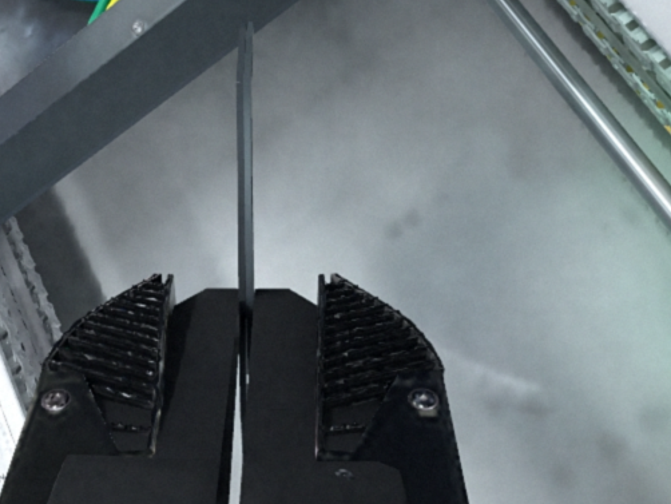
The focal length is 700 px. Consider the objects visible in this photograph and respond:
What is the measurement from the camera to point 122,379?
13.6 cm

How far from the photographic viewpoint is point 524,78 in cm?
37.6

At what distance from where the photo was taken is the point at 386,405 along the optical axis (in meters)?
0.134

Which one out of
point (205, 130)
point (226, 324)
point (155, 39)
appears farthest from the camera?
point (205, 130)

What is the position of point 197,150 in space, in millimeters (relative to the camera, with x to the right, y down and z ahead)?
(-87, -64, 431)

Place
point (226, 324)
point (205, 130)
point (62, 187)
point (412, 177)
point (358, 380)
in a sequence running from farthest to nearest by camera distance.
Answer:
1. point (62, 187)
2. point (205, 130)
3. point (412, 177)
4. point (226, 324)
5. point (358, 380)

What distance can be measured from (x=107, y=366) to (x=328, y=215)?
0.880 ft

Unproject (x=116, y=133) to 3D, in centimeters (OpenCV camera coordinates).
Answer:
(-10.4, -5.7, 32.2)

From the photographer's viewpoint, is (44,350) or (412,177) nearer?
(44,350)

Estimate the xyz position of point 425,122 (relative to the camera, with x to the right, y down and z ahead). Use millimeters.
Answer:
(50, -73, 390)

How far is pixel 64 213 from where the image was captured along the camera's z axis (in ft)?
1.498

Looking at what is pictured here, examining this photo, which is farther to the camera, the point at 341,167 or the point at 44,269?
the point at 44,269

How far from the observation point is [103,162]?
45.1 cm

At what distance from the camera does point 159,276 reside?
17.0cm

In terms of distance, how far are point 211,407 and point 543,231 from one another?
269 millimetres

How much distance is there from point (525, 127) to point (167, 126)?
0.219 meters

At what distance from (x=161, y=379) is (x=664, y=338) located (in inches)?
11.15

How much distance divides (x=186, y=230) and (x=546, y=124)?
0.713ft

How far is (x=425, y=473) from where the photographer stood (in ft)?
0.397

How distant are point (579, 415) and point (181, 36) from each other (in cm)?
25.8

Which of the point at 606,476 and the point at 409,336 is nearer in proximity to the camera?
the point at 409,336

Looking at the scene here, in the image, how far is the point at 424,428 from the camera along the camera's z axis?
0.129m

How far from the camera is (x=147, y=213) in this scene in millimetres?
437
